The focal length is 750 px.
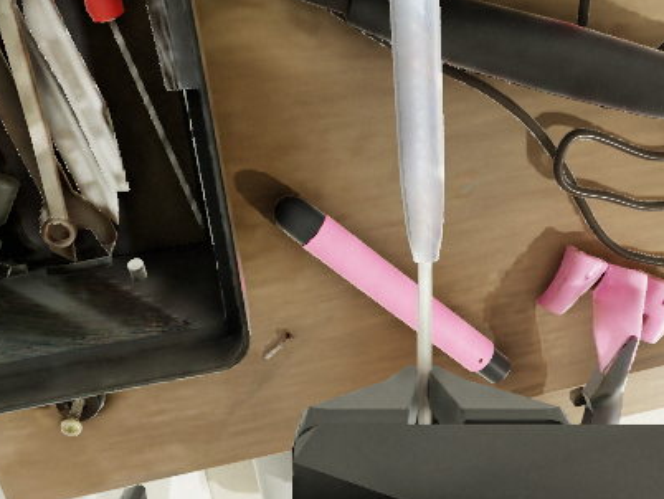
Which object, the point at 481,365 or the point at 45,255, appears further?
the point at 481,365

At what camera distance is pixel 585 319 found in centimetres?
40.4

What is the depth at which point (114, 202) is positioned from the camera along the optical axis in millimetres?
323

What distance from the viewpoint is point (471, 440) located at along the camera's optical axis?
125 mm

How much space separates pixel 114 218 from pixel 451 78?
0.164 metres

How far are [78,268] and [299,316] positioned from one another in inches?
4.18

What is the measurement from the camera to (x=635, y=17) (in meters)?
0.349

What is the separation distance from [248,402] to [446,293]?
118 millimetres

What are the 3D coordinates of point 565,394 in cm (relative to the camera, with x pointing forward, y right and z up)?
(52.9, 16.9, -10.4)

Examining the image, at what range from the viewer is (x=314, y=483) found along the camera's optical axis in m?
0.122

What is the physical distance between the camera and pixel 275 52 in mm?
336

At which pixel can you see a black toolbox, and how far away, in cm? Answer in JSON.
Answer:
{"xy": [17, 331], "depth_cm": 30.5}

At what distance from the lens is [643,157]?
36.9 cm

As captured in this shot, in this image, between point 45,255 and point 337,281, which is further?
point 337,281

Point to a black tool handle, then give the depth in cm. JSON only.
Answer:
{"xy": [555, 71], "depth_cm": 31.7}

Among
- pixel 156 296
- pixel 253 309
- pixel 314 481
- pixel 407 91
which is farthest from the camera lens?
pixel 253 309

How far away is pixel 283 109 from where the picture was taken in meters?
0.345

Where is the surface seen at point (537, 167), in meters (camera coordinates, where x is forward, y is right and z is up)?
(0.370, 0.104, 0.041)

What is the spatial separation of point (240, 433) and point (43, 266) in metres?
0.130
